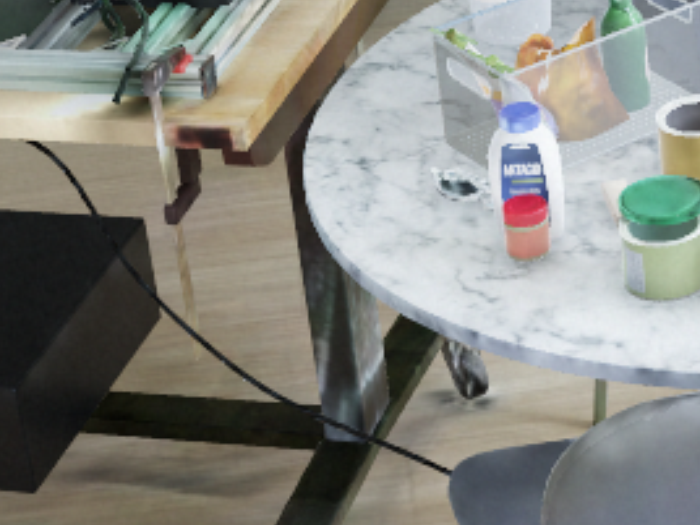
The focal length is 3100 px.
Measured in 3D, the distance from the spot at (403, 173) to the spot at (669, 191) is 1 foot.
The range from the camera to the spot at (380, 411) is 13 feet.
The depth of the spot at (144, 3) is 12 feet.
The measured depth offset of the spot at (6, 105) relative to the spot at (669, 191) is 2 feet.
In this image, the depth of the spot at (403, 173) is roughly 11 feet.
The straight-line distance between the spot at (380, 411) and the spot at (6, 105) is 2 feet.
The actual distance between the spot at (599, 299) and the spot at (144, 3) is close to 3 feet.
